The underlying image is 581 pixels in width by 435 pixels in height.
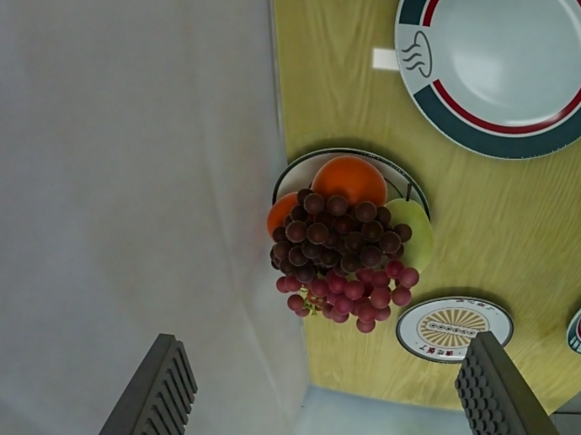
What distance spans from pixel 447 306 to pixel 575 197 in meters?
0.227

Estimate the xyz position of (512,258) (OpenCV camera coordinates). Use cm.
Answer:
(26.2, 5.1, 35.5)

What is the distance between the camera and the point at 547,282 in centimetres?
35.6

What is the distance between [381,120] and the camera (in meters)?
0.312

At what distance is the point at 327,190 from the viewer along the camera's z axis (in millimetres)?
312

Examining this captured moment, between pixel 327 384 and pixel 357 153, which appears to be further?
pixel 327 384

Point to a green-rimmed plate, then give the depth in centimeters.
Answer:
(546, 66), 21.6 centimeters

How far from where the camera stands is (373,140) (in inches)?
12.91

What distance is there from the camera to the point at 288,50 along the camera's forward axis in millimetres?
298

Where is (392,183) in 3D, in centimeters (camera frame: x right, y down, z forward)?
(10.3, -3.5, 34.2)

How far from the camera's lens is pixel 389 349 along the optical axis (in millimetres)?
552

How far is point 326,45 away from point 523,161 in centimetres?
21.8

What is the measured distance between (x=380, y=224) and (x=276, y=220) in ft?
0.381

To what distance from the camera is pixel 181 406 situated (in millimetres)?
86

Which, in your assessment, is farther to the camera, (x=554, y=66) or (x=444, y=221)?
(x=444, y=221)

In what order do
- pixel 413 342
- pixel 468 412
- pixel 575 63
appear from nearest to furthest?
pixel 468 412 < pixel 575 63 < pixel 413 342

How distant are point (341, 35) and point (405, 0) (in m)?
0.070

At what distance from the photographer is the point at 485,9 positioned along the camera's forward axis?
0.210 metres
